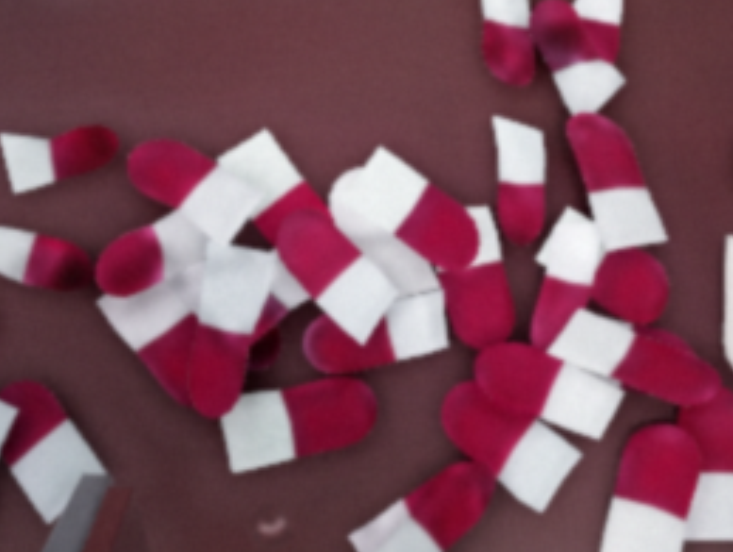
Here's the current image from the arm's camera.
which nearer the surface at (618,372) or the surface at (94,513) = The surface at (94,513)
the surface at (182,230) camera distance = 31.0 centimetres
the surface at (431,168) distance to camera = 31.6 centimetres
